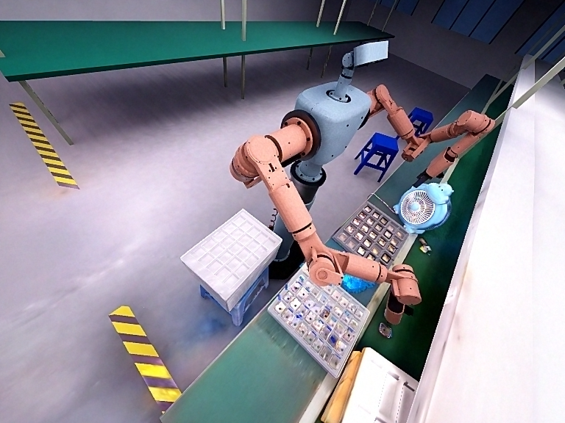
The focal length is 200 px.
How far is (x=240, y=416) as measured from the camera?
58.6 centimetres

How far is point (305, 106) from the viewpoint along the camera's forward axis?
0.622 m

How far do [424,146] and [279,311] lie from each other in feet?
3.449

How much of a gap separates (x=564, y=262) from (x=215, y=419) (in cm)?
112.4

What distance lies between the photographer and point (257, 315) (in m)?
0.751

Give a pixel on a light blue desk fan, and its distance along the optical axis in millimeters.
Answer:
[418,211], 1084 millimeters

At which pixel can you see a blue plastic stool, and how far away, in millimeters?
[238,316], 1182 millimeters

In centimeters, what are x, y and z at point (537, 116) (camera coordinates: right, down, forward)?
(184.0, -68.8, 140.9)

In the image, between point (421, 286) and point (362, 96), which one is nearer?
point (362, 96)

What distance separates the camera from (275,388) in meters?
0.637

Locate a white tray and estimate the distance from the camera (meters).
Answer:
[228, 258], 0.923 meters

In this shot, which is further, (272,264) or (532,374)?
(272,264)

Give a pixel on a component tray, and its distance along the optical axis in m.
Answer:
(318, 299), 0.785 m

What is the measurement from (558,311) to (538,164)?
863 millimetres

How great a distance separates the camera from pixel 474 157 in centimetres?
185.0

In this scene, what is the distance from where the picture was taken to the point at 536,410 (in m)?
0.341

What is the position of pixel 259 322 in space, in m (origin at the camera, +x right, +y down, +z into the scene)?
(-0.088, 0.419, 0.739)

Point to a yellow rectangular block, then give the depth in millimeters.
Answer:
(334, 412), 594 millimeters

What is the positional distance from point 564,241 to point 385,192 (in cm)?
75.4

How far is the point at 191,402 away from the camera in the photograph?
585 mm

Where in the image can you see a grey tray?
(391, 226)

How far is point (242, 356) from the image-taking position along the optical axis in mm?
670

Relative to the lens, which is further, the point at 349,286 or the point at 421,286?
the point at 421,286
